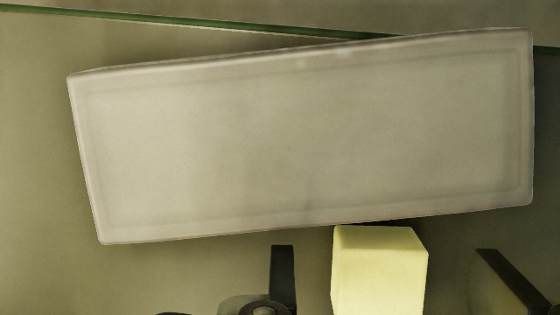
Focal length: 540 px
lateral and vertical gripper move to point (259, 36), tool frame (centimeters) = left: 3.7, up: 7.1
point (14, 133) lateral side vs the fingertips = left
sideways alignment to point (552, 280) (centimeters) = right: 6.7
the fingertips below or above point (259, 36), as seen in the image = below
